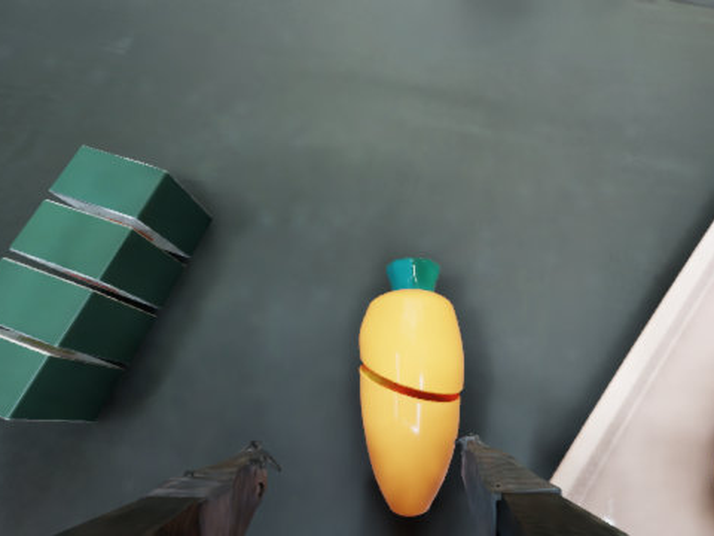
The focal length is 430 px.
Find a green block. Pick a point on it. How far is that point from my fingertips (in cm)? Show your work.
Where the fingertips would meet: at (371, 452), depth ~ 11.3 cm
Green block: at (39, 305), depth ~ 14.1 cm
Forward = object depth - fingertip depth = 14.1 - 11.3 = 2.8 cm
Right of the fingertips ~ -11.2 cm
Down from the fingertips ~ -3.6 cm
Total distance = sqrt(forward**2 + right**2 + down**2) = sqrt(2.8**2 + (-11.2)**2 + (-3.6)**2) = 12.1 cm
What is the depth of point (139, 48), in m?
0.233
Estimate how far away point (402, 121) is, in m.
0.210
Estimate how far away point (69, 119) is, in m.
0.217
